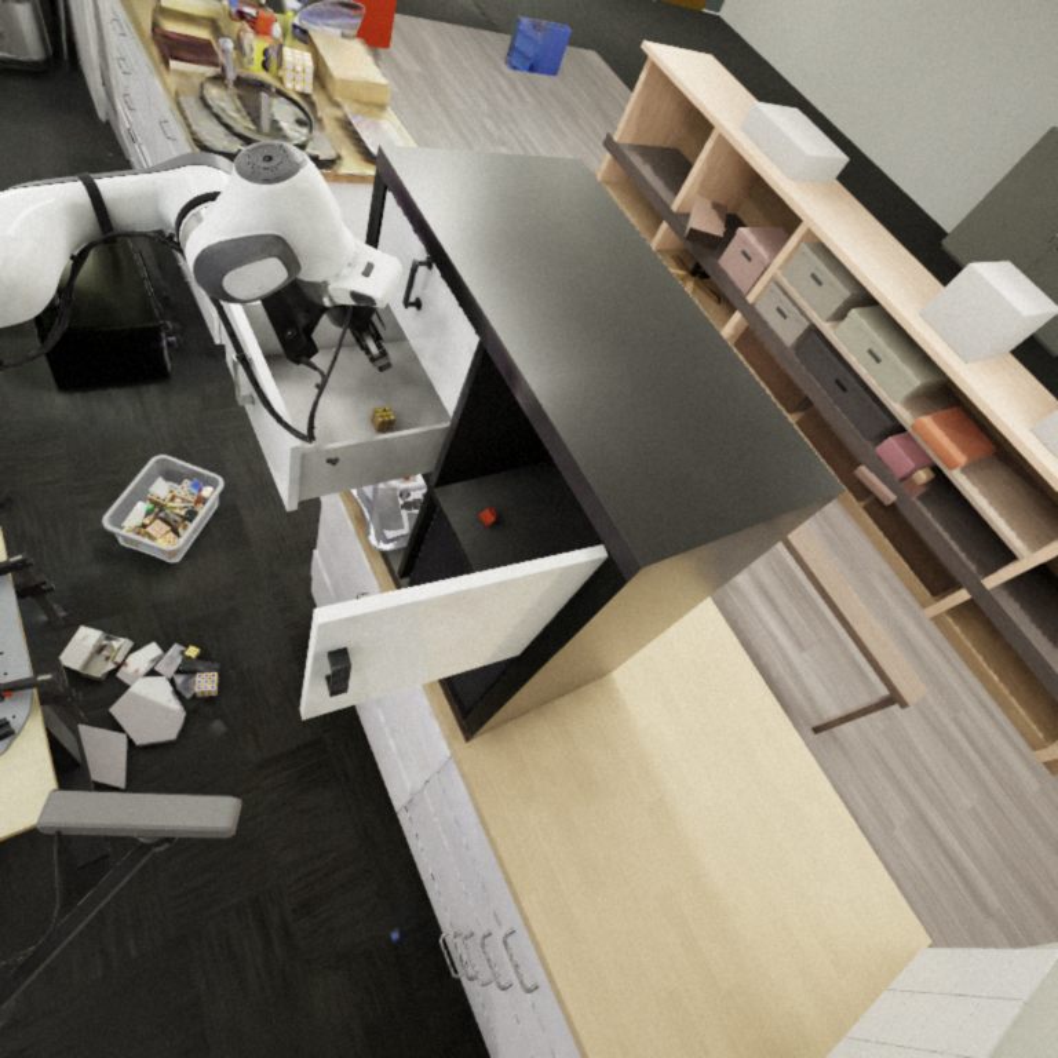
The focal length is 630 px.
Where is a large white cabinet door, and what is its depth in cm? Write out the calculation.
Position in the image: (489, 615)
Opposite edges: (306, 665), (586, 580)
Size in the image = sqrt((586 - 306)^2 + (665 - 580)^2) = 293 px
True size ≈ 33.8 cm
Depth = focal length * true size / size in the image = 630 * 33.8 / 293 = 72.7 cm
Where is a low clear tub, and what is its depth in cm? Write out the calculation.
Position in the image: (116, 517)
Opposite edges: (134, 549), (192, 465)
Size in the image = sqrt((192 - 134)^2 + (549 - 465)^2) = 102 px
True size ≈ 34.2 cm
Depth = focal length * true size / size in the image = 630 * 34.2 / 102 = 211.2 cm
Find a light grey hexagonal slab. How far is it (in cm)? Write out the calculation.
Position in the image: (141, 704)
Opposite edges: (131, 686), (175, 741)
Size in the image = sqrt((175 - 131)^2 + (741 - 686)^2) = 70 px
True size ≈ 21.9 cm
Depth = focal length * true size / size in the image = 630 * 21.9 / 70 = 197.1 cm
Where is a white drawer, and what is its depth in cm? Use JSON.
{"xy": [444, 321], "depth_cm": 92.3}
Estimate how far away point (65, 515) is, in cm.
211.8
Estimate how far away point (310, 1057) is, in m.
1.612
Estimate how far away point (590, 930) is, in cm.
117.8
